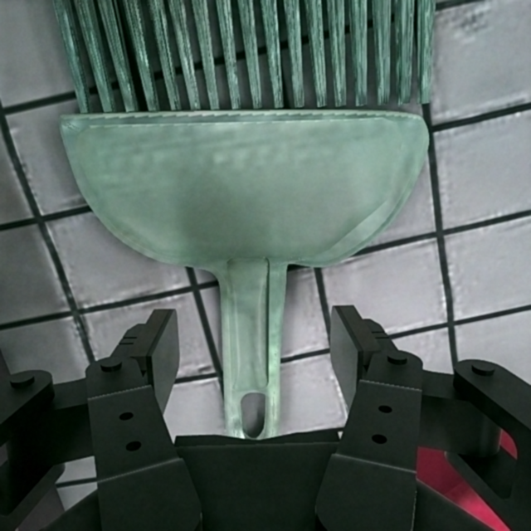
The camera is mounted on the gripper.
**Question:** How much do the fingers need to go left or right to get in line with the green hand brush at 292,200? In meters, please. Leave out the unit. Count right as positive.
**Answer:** +0.013

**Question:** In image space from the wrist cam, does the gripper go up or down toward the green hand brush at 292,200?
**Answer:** up

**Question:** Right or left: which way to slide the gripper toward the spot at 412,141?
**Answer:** right

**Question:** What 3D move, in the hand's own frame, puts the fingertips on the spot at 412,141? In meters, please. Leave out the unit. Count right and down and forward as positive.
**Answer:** [+0.053, -0.063, +0.015]

